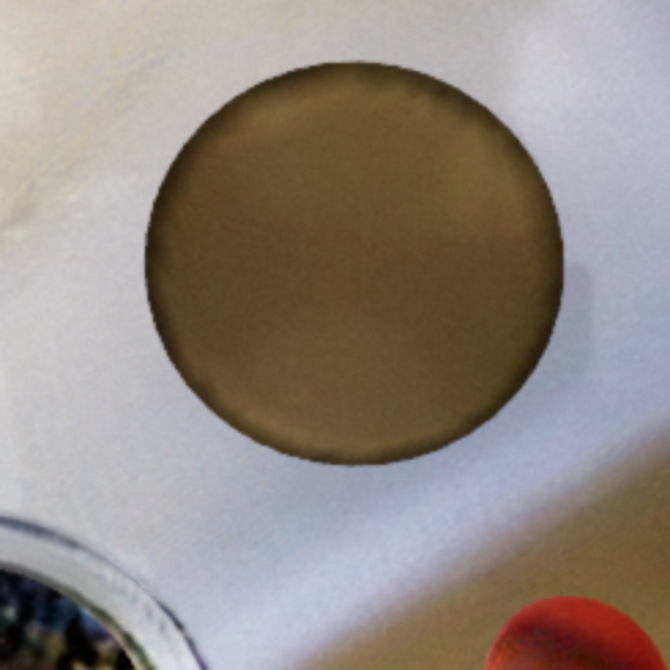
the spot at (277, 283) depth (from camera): 8 inches
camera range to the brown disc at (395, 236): 8 inches
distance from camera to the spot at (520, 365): 8 inches
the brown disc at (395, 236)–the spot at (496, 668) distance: 4 inches
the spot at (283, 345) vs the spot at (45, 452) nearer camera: The spot at (283, 345)
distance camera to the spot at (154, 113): 8 inches
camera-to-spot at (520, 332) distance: 8 inches
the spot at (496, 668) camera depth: 9 inches
